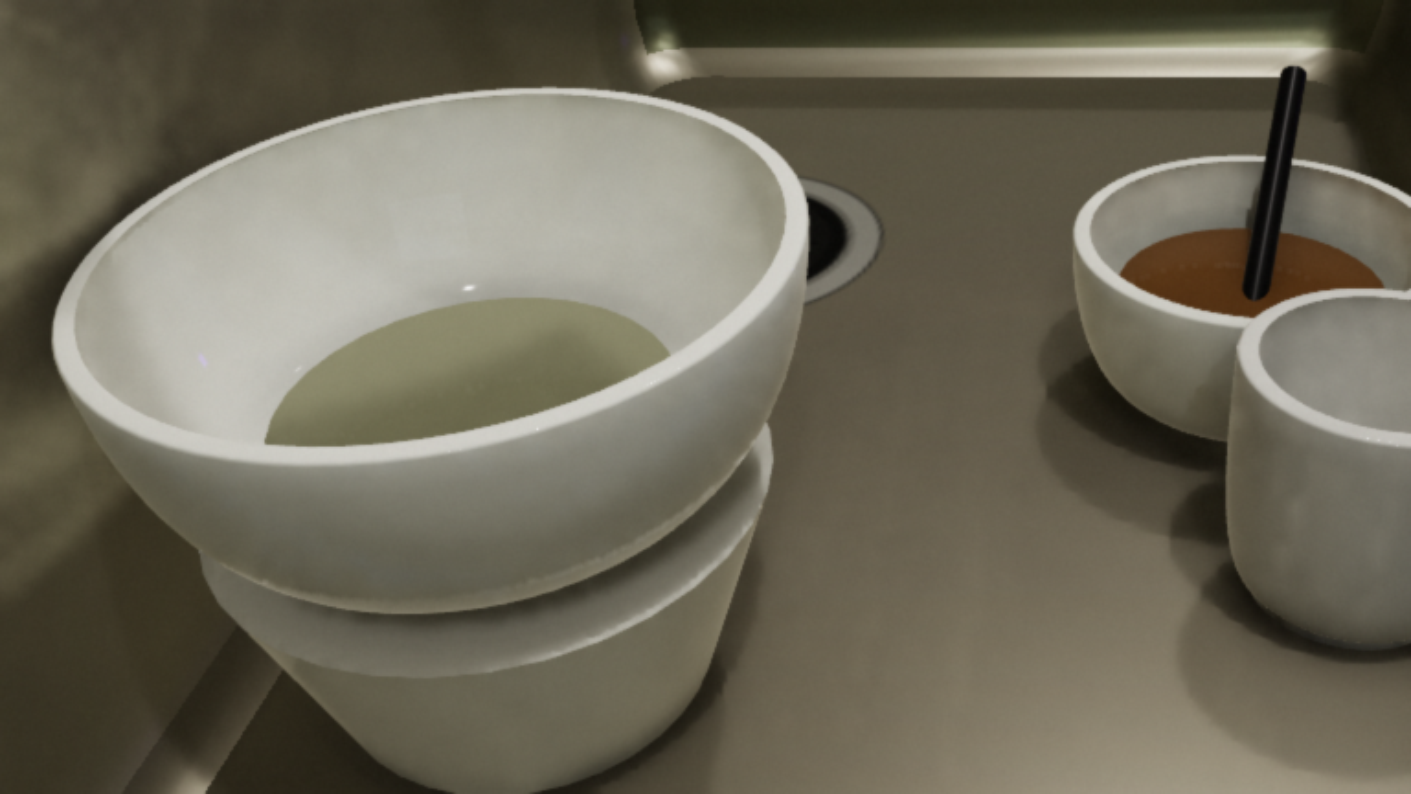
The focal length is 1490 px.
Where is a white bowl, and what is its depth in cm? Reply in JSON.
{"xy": [399, 374], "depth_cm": 36.9}
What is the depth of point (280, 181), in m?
0.39
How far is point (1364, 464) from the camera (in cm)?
32.9
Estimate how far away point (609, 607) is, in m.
0.32
